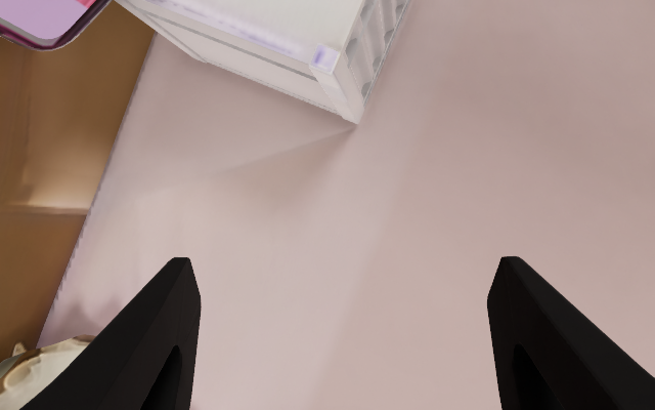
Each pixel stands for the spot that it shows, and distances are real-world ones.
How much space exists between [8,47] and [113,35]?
6.1cm

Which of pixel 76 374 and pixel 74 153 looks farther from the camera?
pixel 74 153

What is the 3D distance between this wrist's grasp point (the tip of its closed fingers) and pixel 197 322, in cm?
2.9

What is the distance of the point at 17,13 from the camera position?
160mm

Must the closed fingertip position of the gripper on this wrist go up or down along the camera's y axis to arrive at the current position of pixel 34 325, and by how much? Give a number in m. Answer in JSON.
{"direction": "down", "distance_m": 0.051}

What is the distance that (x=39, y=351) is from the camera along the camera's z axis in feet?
0.832

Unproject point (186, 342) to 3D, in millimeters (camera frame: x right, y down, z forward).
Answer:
(-25, 24, 89)

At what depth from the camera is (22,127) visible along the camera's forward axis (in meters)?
0.210

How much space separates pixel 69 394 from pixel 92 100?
0.220 metres

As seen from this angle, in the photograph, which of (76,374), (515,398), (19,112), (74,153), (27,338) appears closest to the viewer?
(76,374)

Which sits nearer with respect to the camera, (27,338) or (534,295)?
(534,295)

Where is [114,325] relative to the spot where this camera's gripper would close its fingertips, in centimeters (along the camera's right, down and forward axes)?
(-3.3, 0.3, -2.5)

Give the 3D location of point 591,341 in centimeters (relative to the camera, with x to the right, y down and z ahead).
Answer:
(3.5, 1.8, 6.7)

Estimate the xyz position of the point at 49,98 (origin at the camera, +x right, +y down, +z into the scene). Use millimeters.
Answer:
(-120, -46, 219)

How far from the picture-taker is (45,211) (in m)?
0.245

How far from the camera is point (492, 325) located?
0.316ft

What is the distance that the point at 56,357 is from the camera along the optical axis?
25.8cm

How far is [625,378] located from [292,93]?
0.217 metres

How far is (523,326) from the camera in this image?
0.081 metres

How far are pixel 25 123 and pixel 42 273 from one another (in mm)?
88

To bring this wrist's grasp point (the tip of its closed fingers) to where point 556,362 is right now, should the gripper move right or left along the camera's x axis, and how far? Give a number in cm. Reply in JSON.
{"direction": "right", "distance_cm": 2.8}

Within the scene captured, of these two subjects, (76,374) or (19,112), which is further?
(19,112)

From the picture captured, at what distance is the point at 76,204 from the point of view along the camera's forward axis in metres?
0.267

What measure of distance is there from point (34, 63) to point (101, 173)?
8.5cm

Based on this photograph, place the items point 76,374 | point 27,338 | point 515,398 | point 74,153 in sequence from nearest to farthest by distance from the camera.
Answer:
point 76,374, point 515,398, point 74,153, point 27,338

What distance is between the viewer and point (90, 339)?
0.897 ft

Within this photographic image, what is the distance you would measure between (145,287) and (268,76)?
0.560 feet
